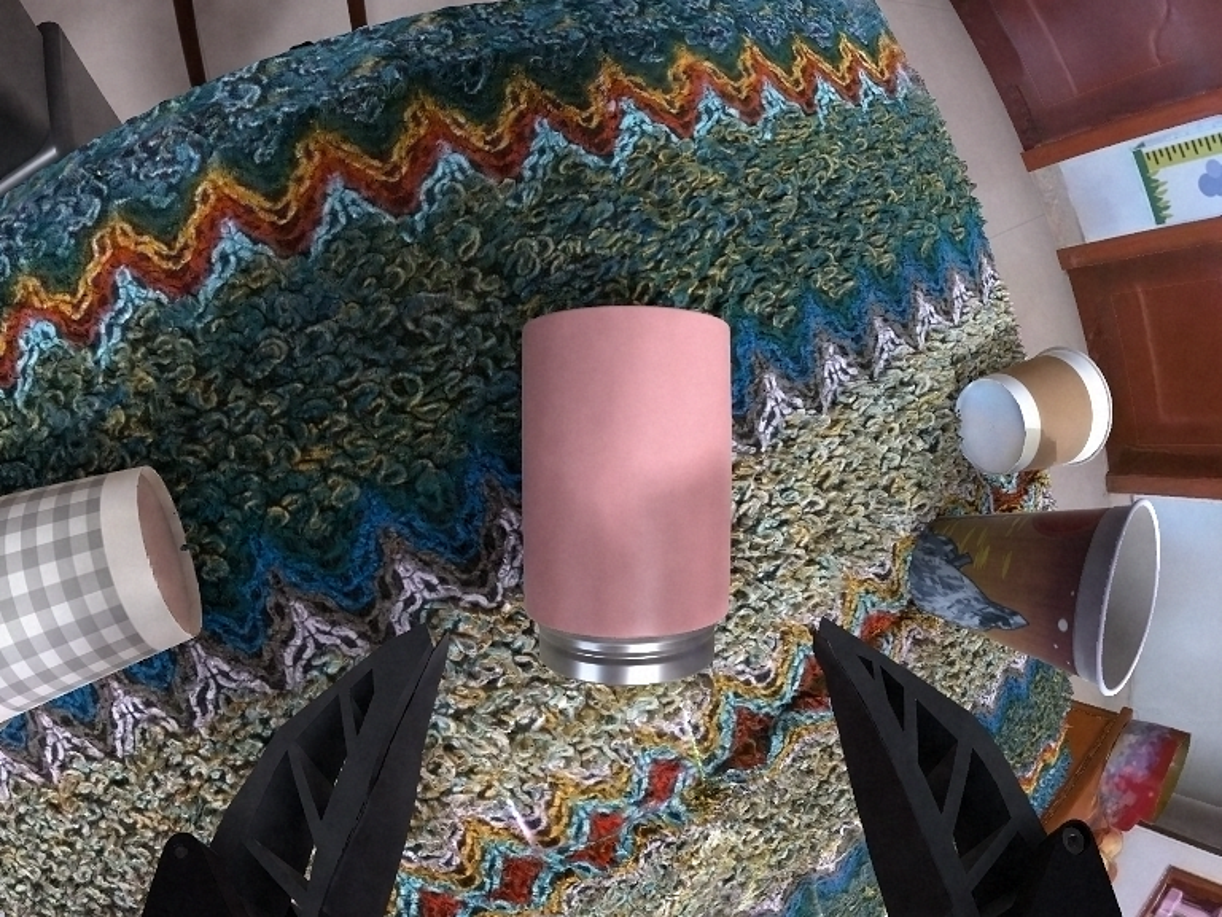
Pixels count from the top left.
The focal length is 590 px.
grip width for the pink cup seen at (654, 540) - 6.2 cm
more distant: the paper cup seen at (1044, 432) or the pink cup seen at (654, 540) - The paper cup
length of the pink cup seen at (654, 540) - 10.6 cm
